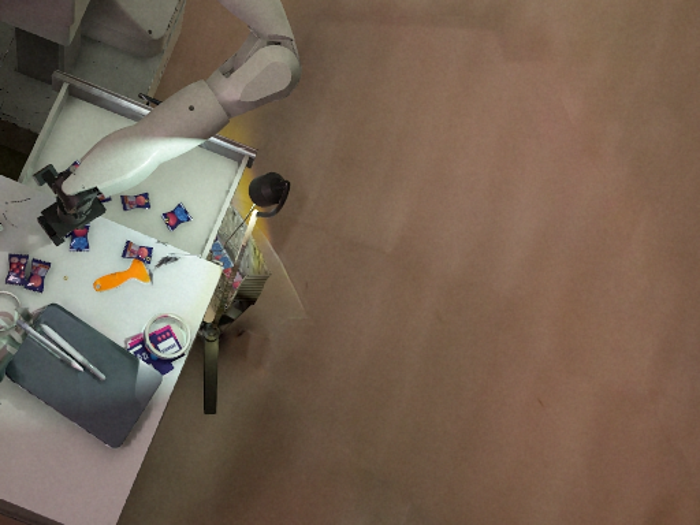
### Measure how far the orange scraper seen at <115, 278> and the dark purple packet seen at <15, 270> are from each other. Report lengths in metres. A rough figure will do.
approx. 0.2 m

### Measure how far the blue packet seen at <171, 218> and the point at <393, 353> are from each other. Report lengths in metres. A rough figure will do.
approx. 0.9 m

### Measure how far the point at <602, 319> and the point at <561, 494> are from each other. Report lengths in metres. A rough figure will do.
approx. 0.5 m

### Measure how far the point at <416, 490> and the point at <293, 401> are from each other. Report lengths in metres. A rough figure will do.
approx. 0.4 m

### Measure how far the point at <260, 148> and the point at <379, 429> are from each other. Report lengths in metres. A rough figure will do.
approx. 0.8 m

### What's the distance from my viewpoint to the orange scraper seen at <115, 278>? Report lengths in metres. A rough figure will do.
approx. 3.2 m

